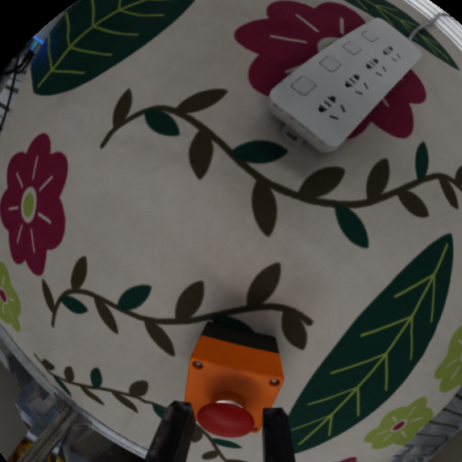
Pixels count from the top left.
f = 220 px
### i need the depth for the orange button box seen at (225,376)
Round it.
15 cm.

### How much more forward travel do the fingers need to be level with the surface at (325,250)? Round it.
About 12 cm along the axis.

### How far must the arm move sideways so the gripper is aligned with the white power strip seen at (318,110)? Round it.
That's 6 cm right.

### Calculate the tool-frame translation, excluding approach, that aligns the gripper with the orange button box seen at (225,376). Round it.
It's 1 cm left and 2 cm down.

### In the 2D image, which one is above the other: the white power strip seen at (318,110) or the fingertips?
In the 2D image, the white power strip seen at (318,110) is above the fingertips.

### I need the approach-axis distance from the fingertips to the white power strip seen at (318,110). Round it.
8 cm more.

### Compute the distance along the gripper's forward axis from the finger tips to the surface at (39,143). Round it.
Around 11 cm forward.

